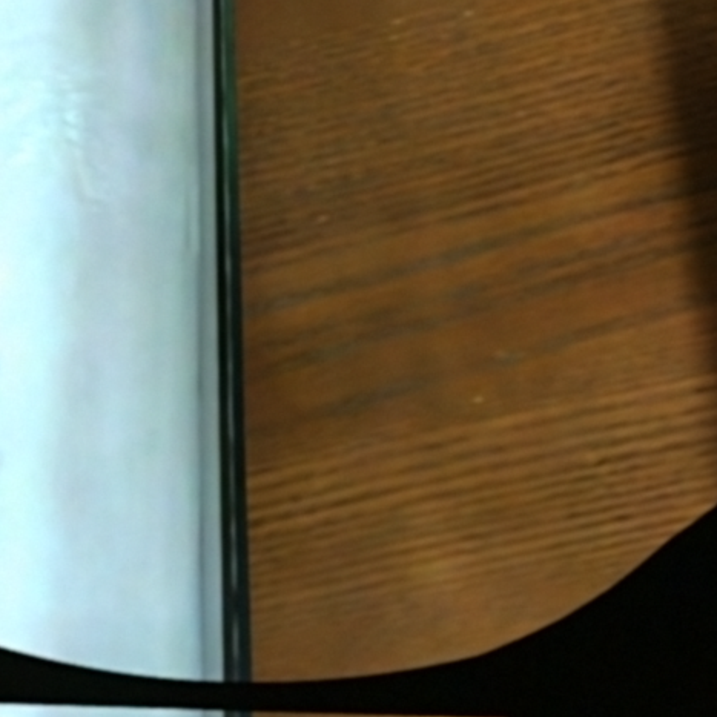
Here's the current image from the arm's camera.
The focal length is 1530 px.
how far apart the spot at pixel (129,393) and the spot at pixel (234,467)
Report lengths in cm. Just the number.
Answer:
4.4
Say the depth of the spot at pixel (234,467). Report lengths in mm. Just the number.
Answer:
205
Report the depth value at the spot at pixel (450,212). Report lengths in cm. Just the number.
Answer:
26.9
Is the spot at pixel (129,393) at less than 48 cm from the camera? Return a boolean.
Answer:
true
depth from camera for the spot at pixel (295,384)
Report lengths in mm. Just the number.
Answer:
257
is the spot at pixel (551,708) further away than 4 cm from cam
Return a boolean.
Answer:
false
